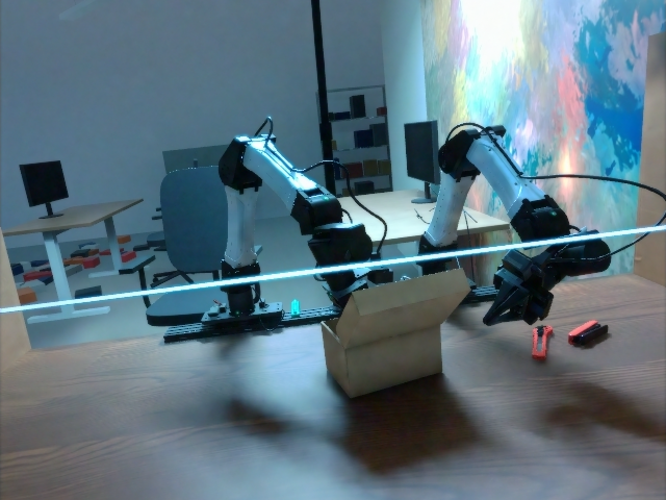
**Camera distance of the cardboard box seen at (407, 332)? Use meters. Roughly is fine.**
0.88

**Which is the far one, the stapler seen at (585, 333) or the surface at (573, 485)?**
stapler seen at (585, 333)

**Find the distance between the cardboard box seen at (407, 332) and the stapler seen at (585, 333). Use meters. Roughly is fine.**
0.38

**Roughly how far is the surface at (572, 371) from the red box cutter seen at (541, 338) in the actual scene? Use meters. Roughly is fine.**
0.13

**What's the distance to the red box cutter seen at (541, 338) from the camera position? Use meters. Roughly is fine.**
1.01

